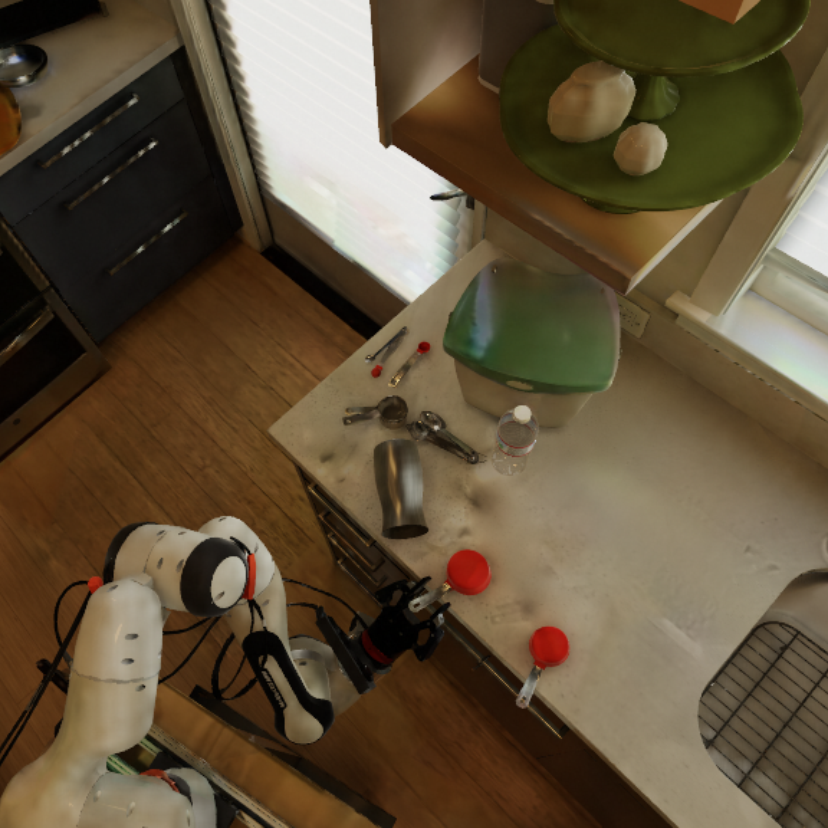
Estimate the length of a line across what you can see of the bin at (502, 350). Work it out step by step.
Physical span ≈ 27.3 cm
Edges: (447, 324), (617, 361)
Span in the image = √((617 - 447)² + (361 - 324)²) = 174 px
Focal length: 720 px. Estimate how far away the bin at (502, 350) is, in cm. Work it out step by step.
Depth = focal length × physical span / span in the image = 720 × 27.3 / 174 = 113.0 cm
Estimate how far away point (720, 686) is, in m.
1.308
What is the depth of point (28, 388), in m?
2.326
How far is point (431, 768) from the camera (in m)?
1.916
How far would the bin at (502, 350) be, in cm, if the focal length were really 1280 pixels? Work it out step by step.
Depth = focal length × physical span / span in the image = 1280 × 27.3 / 174 = 200.8 cm
